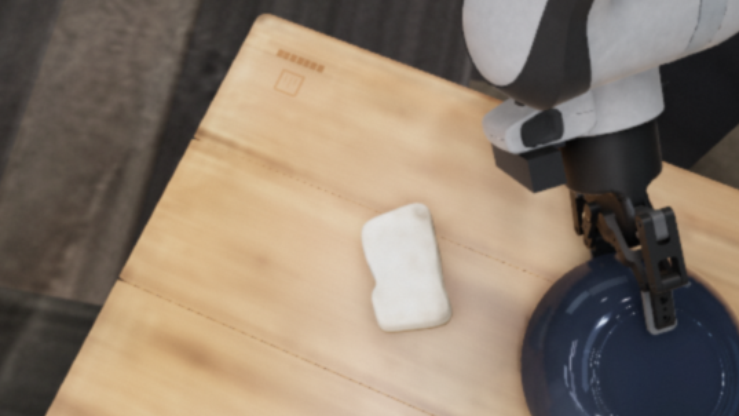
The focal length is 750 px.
* **the spot at pixel (520, 109) camera depth:** 54.2cm.
* **the white block seen at (409, 248) depth estimate:** 66.5cm.
* **depth offset the spot at pixel (124, 3) relative to the spot at pixel (434, 128):** 64.3cm.
* **farther from camera (the spot at pixel (245, 19) vs the spot at pixel (603, 360)):** The spot at pixel (245, 19).
* **the spot at pixel (76, 300) z distance from camera:** 120.9cm.
